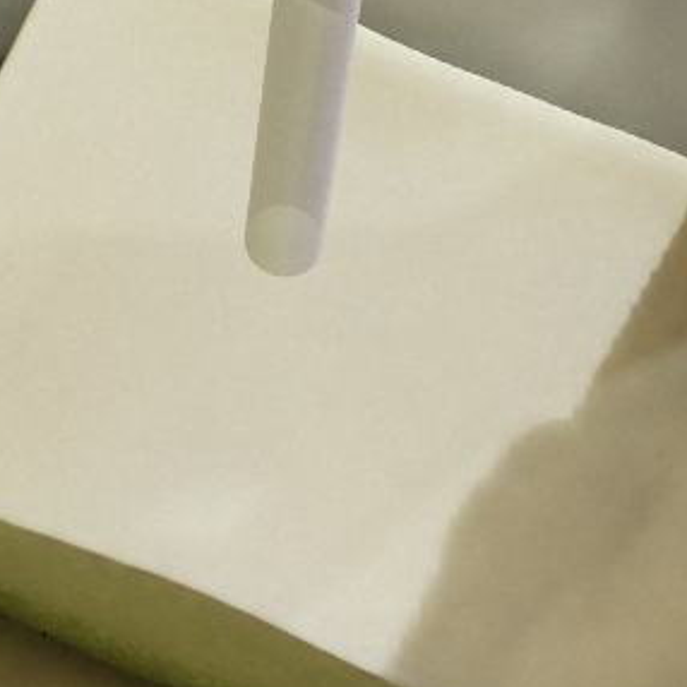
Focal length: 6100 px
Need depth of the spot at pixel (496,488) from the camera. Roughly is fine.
61 cm

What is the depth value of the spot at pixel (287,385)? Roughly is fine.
61 cm

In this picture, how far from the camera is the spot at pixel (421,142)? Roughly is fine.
62 cm

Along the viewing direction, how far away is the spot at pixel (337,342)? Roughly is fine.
61 cm

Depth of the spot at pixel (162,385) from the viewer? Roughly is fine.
61 cm

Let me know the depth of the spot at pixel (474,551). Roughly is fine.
60 cm

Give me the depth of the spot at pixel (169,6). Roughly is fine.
63 cm

